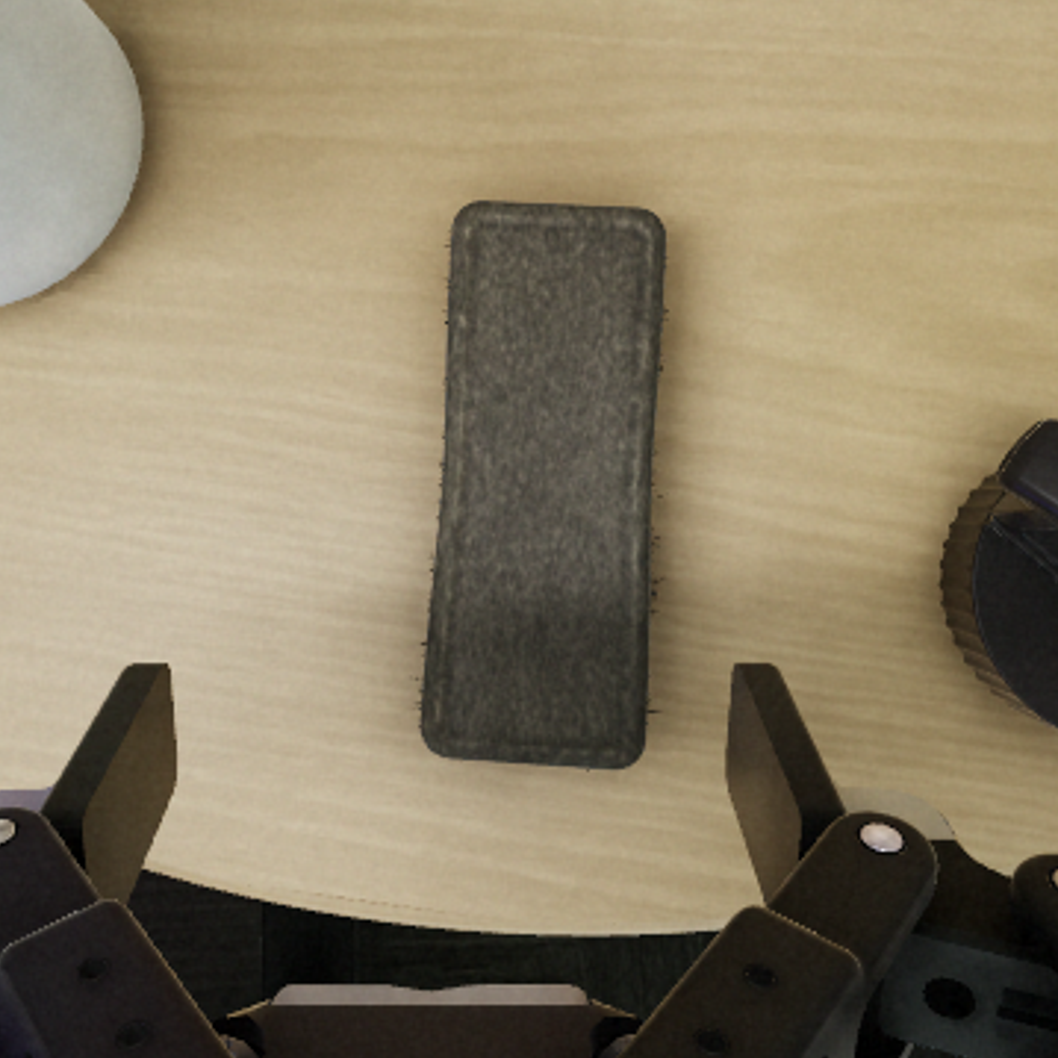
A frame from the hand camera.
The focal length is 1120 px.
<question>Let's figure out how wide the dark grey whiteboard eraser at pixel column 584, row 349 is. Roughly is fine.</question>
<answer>Around 5 centimetres across.</answer>
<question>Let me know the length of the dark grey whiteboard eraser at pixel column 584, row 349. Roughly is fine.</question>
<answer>13 centimetres.</answer>
